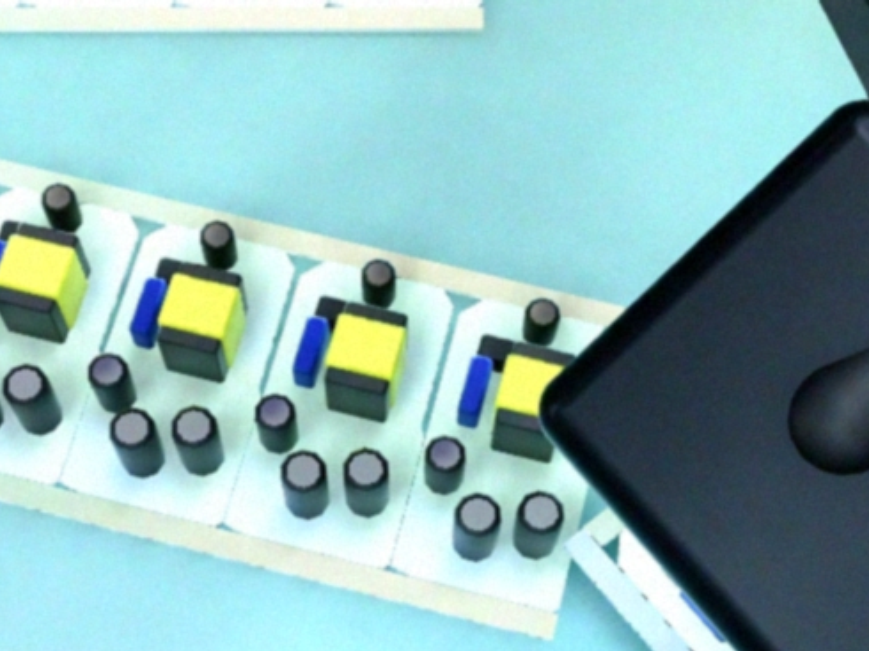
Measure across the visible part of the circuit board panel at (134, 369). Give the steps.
Actual size ≈ 6.4 cm
Edge pixels: (98, 526), (175, 200)
Size in the image = √((175 − 98)² + (526 − 200)²) = 335 px
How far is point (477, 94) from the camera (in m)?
0.337
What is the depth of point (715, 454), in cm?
15.2
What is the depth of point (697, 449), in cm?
15.3
